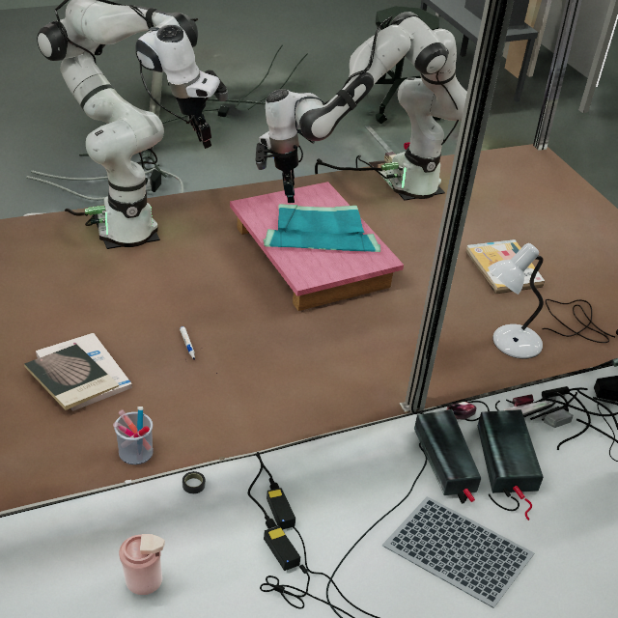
Question: What's the range from the camera to the white book at 91,339, in feet?
Answer: 8.6 feet.

Question: What's the length of the vector from the dark book at 72,363 to the white book at 91,339, in feet?
Answer: 0.4 feet.

Question: Depth reading at the dark book at 72,363, in feet?
Answer: 8.3 feet.

Question: What's the distance from my viewpoint to the desk lamp at 513,278, in feet?
Answer: 8.4 feet.

Question: the depth at the power supply at 454,473, in feet?
Answer: 7.6 feet.

Question: Please tell me the depth of the teal cloth at 342,228 as seen from the camera. I need it in feet.
Answer: 9.8 feet.

Question: Between point 278,115 and the calibration board at 449,556, what's closest to the camera?
Answer: The calibration board at 449,556.

